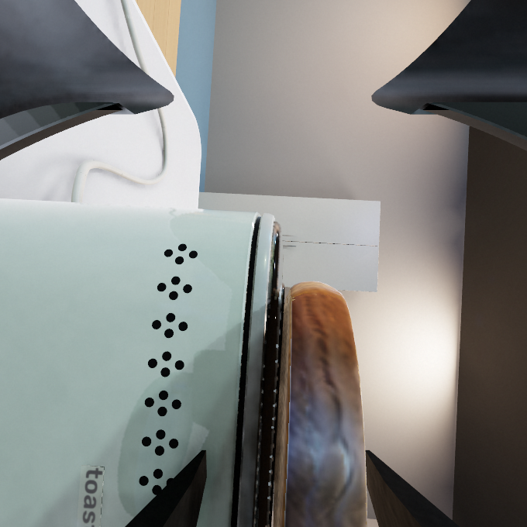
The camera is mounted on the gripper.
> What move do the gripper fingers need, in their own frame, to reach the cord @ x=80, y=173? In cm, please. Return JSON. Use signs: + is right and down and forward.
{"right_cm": -16.1, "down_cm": -14.0, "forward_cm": 12.4}
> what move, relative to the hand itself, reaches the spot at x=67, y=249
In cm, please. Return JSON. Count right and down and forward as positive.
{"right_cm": -9.3, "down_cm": -7.7, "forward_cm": 2.6}
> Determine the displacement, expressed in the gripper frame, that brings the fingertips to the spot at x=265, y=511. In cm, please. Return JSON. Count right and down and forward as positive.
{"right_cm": -0.8, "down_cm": 3.4, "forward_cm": 1.5}
